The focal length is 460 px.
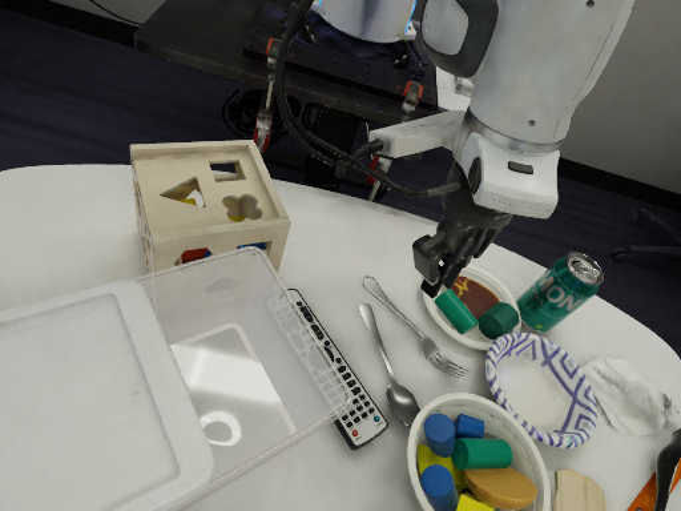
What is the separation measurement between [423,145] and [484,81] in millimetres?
84

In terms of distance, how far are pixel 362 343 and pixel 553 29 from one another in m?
0.396

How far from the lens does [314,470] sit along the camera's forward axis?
47.1cm

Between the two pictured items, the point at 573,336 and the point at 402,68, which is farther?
the point at 402,68

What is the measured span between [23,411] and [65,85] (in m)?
1.966

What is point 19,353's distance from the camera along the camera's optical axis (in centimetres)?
35.2

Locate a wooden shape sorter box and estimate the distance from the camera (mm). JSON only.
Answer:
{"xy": [168, 164], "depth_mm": 508}

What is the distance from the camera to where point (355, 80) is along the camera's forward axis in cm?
68.8

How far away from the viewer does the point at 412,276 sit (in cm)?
68.1

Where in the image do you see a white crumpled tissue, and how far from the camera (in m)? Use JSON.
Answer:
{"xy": [637, 395], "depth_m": 0.616}

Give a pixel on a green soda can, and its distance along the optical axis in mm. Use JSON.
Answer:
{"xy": [559, 285], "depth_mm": 606}

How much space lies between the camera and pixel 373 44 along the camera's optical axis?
78.3 cm

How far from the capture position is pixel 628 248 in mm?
2069

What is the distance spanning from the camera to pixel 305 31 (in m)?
0.714

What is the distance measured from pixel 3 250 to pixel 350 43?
58.6 cm

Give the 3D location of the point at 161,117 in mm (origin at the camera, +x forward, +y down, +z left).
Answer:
(1909, -575, 748)

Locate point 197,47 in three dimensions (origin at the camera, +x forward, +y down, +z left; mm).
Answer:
(657, -299, 206)

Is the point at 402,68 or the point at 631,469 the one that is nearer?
the point at 631,469

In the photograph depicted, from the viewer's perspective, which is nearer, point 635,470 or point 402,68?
point 635,470

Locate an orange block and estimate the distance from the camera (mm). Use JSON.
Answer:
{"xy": [504, 495], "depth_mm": 434}

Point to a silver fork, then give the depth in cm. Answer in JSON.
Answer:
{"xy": [375, 292], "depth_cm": 63.9}

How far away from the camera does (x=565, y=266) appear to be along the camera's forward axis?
1.975 ft
